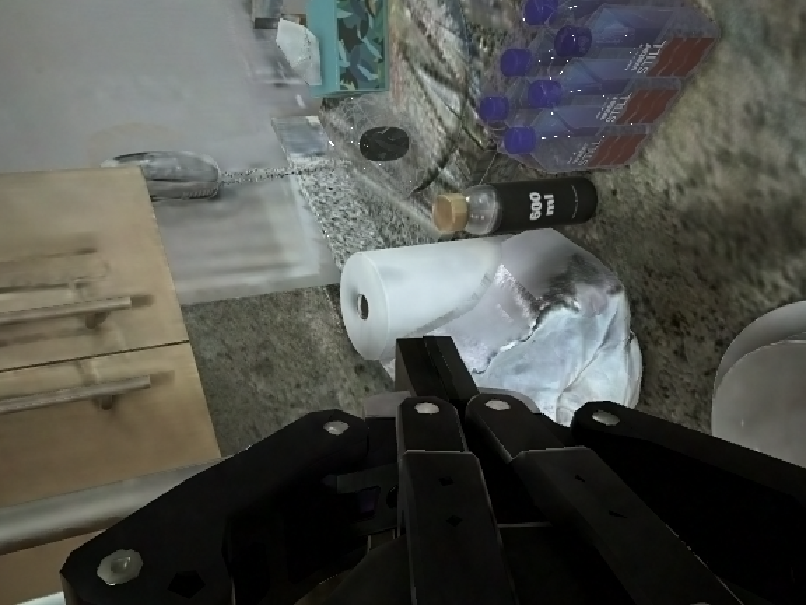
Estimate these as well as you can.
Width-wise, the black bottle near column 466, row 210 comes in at seven centimetres.
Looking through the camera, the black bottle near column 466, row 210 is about eighty-two centimetres away.
